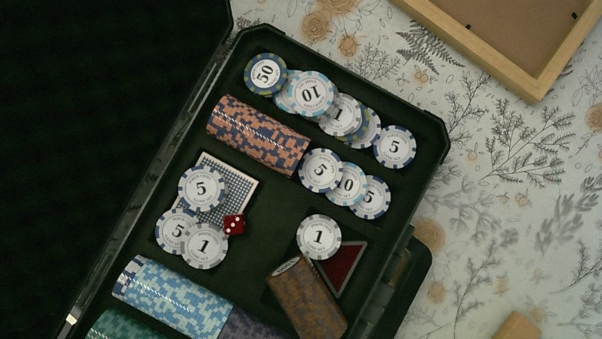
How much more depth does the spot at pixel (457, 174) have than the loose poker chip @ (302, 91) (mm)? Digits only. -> 55
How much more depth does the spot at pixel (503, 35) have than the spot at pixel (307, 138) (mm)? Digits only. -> 50
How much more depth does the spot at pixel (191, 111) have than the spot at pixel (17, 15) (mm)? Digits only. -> 70
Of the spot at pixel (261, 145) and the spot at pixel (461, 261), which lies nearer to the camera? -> spot at pixel (261, 145)
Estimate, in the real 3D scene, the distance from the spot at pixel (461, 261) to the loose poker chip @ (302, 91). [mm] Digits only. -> 234
